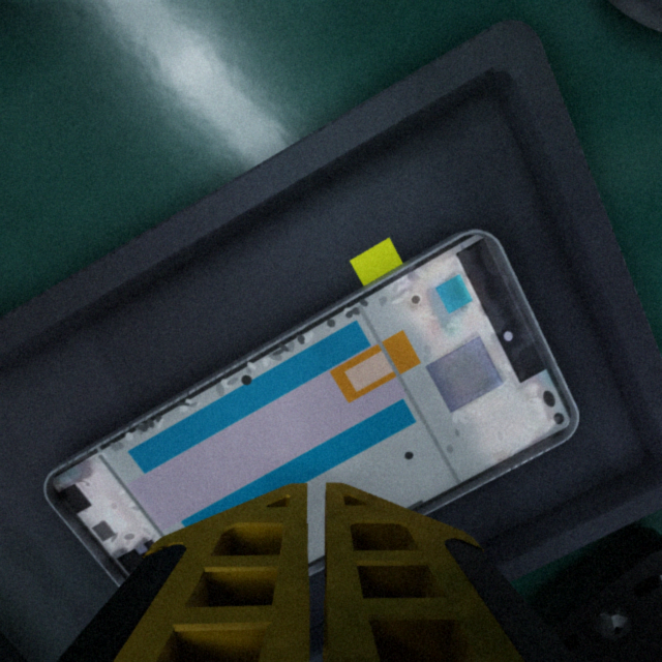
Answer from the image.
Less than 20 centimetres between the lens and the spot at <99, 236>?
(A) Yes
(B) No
A

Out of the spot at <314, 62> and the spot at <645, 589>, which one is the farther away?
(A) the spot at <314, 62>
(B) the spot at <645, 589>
B

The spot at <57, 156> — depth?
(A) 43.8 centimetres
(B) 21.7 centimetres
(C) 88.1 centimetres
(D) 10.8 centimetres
D

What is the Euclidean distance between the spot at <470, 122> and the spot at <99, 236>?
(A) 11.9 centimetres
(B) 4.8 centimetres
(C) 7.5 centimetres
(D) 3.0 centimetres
A

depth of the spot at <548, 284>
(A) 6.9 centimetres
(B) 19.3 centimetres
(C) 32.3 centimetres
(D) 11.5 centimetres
D

